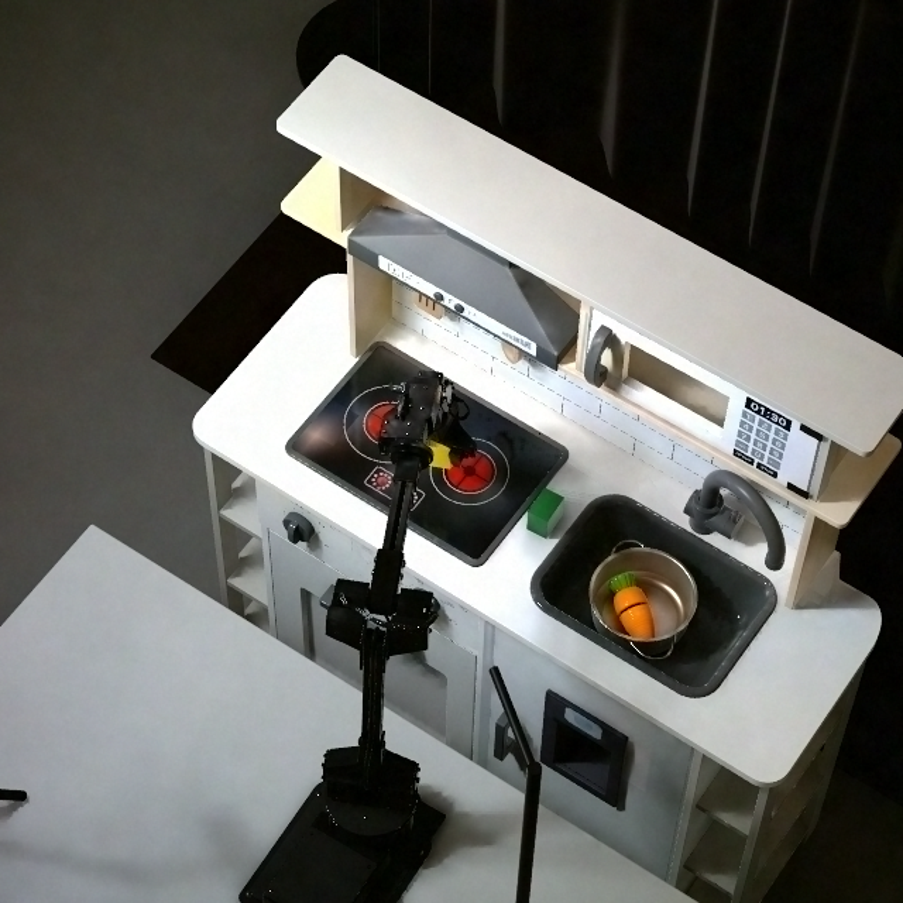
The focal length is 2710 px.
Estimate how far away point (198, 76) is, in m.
4.130
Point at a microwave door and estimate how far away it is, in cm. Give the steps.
Location: (632, 360)
Edge pixels: (588, 343), (814, 469)
Size in the image = √((814 - 588)² + (469 - 343)²) = 259 px
Actual size ≈ 26.1 cm
Depth = focal length × actual size / size in the image = 2710 × 26.1 / 259 = 273.1 cm
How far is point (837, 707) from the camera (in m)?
3.151
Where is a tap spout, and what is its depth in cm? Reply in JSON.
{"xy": [751, 500], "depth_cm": 292.5}
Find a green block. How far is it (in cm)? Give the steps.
Location: (545, 508)
Edge pixels: (533, 531), (558, 494)
Size in the image = √((558 - 533)² + (531 - 494)²) = 45 px
Actual size ≈ 5.2 cm
Depth = focal length × actual size / size in the image = 2710 × 5.2 / 45 = 313.2 cm
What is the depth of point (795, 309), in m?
2.742
